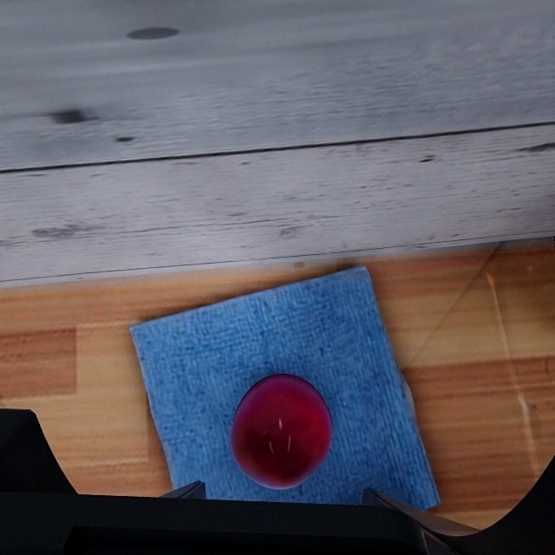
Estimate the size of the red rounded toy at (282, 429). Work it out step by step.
Real size ≈ 4.4 cm
Edges: (256, 482), (306, 381)
Size in the image = √((306 − 256)² + (482 − 381)²) = 113 px
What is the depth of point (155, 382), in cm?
20.7
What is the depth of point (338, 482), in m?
0.197
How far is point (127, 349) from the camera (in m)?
0.218
